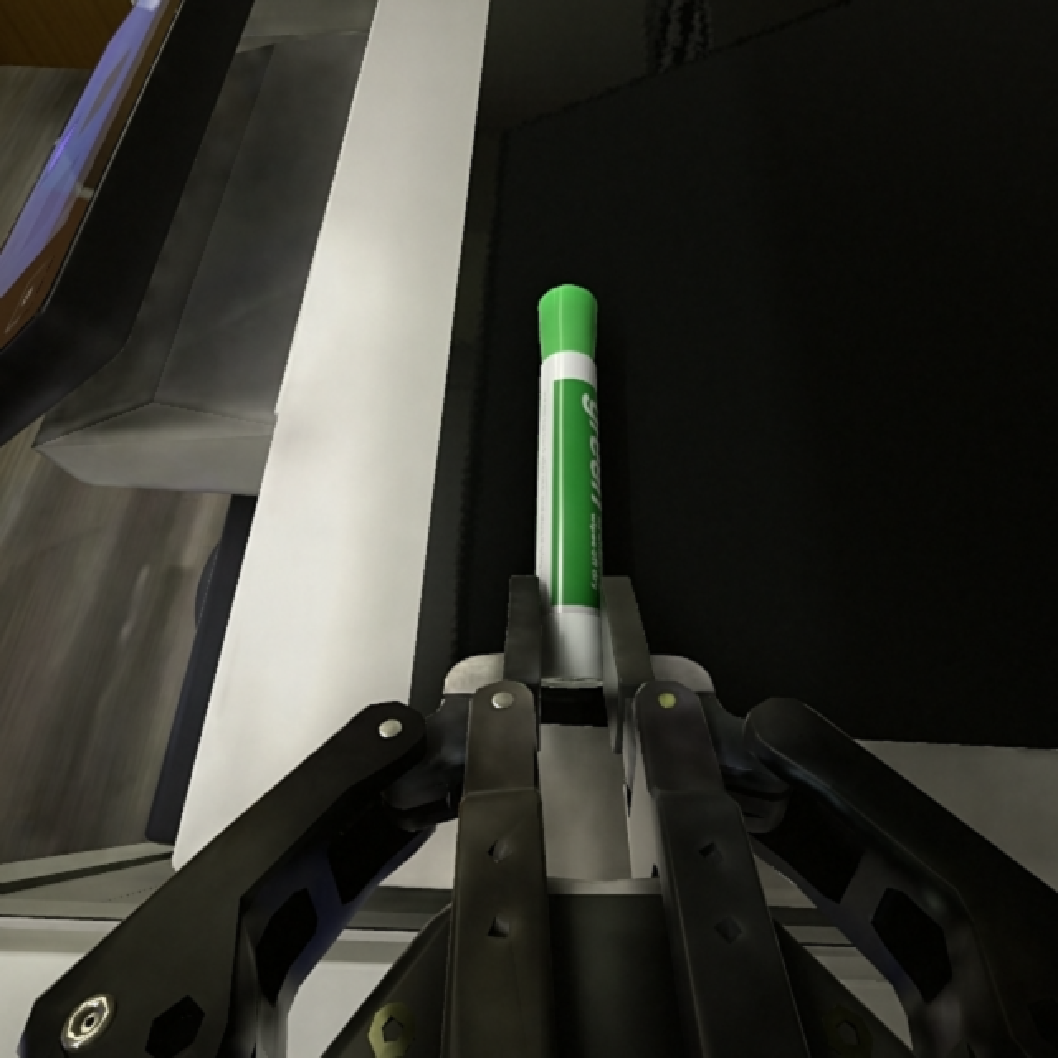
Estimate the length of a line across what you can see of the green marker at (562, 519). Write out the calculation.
True size ≈ 1.6 cm
Endpoints: (537, 519), (601, 519)
Size in pixels = 601 - 537 = 64 px
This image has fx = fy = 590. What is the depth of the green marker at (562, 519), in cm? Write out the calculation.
Depth = focal length · true size / size in pixels = 590 · 1.6 / 64 = 14.8 cm
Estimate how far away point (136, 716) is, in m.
1.113
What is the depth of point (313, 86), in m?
0.298
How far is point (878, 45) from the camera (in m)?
0.266
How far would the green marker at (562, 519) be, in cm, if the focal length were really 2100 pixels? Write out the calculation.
Depth = focal length · true size / size in pixels = 2100 · 1.6 / 64 = 52.5 cm
